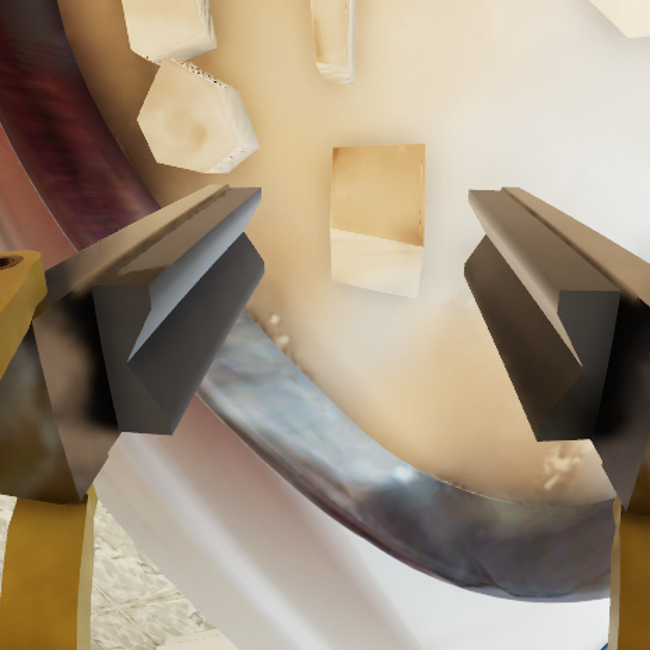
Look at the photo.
The camera is separated from the spot at (287,49) by 0.16 m.
Of the flat rectangular slab located at (372,214) and the spot at (83,636), the more remote from the camera is the flat rectangular slab located at (372,214).
The distance from the camera to the spot at (407,456) comes out to 0.22 m.
Of the spot at (231,30) and the spot at (473,477), the one in front from the camera's view is the spot at (231,30).
